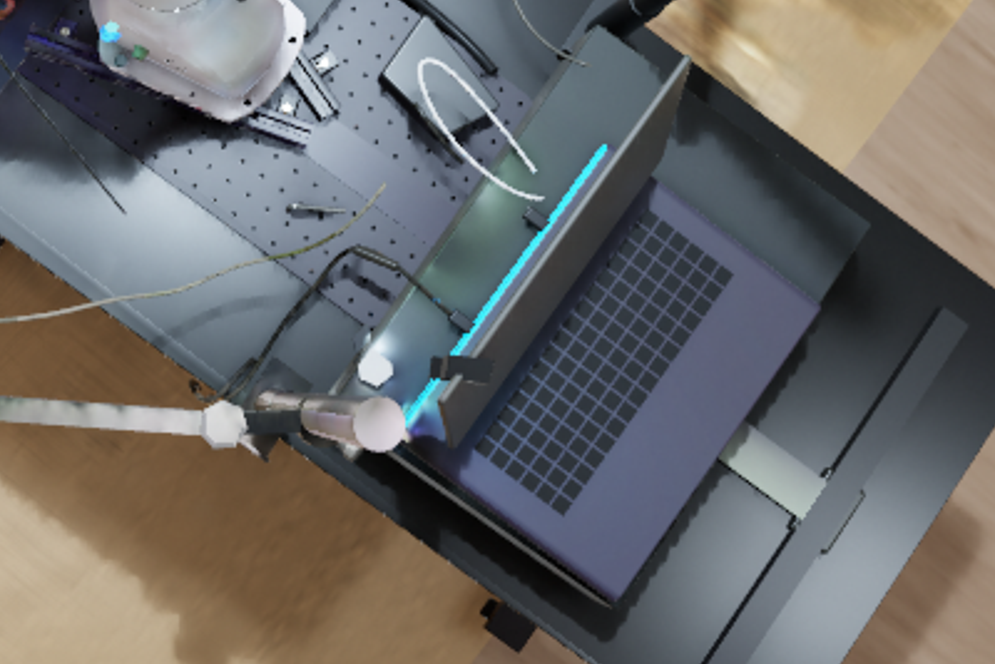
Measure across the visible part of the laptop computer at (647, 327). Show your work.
Actual size: about 27.8 cm
Endpoints: (532, 243), (753, 404)
Apparent size = sqrt((753 - 532)^2 + (404 - 243)^2) = 273 px
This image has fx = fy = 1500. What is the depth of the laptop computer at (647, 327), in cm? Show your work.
Depth = focal length * actual size / apparent size = 1500 * 27.8 / 273 = 152.7 cm
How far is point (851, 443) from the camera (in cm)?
161.8
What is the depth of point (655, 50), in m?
1.640
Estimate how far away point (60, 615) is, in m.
2.299
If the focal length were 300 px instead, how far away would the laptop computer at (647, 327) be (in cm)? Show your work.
Depth = focal length * actual size / apparent size = 300 * 27.8 / 273 = 30.5 cm
